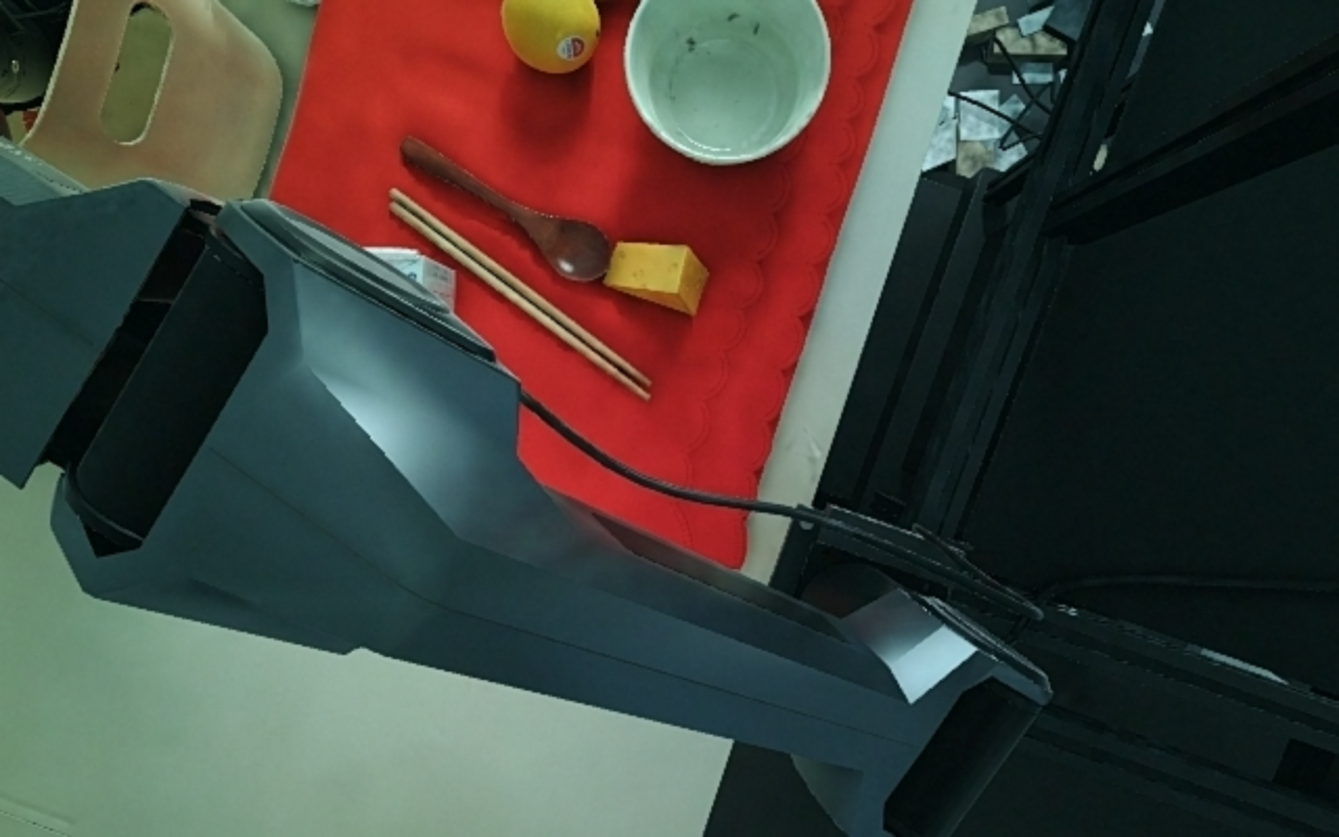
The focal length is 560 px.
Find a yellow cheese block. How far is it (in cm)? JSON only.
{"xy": [683, 281], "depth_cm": 36.0}
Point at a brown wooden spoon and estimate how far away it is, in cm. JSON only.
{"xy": [578, 247], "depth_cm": 40.4}
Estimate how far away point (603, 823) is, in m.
0.425
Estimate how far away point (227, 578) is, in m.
0.120
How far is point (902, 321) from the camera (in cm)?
94.0
